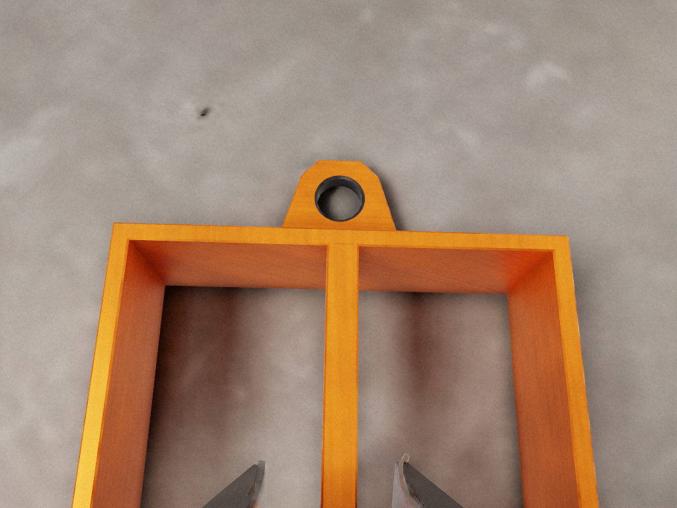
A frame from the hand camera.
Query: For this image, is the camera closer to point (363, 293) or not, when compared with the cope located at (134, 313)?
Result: nope
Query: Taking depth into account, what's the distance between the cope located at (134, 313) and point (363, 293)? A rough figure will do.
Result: about 6 centimetres
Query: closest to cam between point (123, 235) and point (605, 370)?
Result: point (123, 235)
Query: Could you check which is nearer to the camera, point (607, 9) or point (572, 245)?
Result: point (572, 245)
